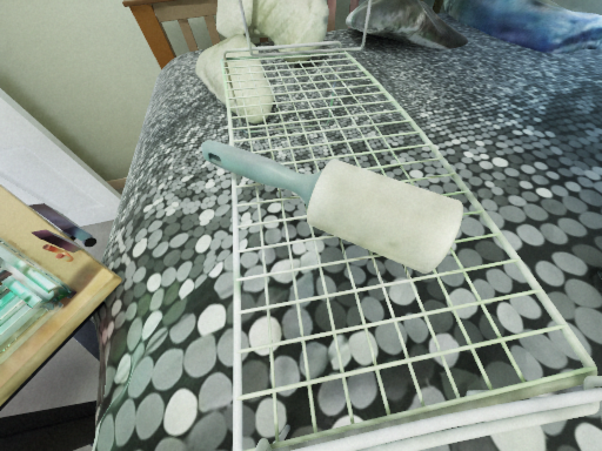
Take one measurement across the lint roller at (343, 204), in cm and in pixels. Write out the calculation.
Real size ≈ 23.1 cm
Edge pixels: (204, 158), (453, 241)
Size in the image = √((453 - 204)² + (241 - 158)²) = 262 px
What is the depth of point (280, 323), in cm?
30.0
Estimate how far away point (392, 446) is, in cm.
12.7
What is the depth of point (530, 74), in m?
0.650
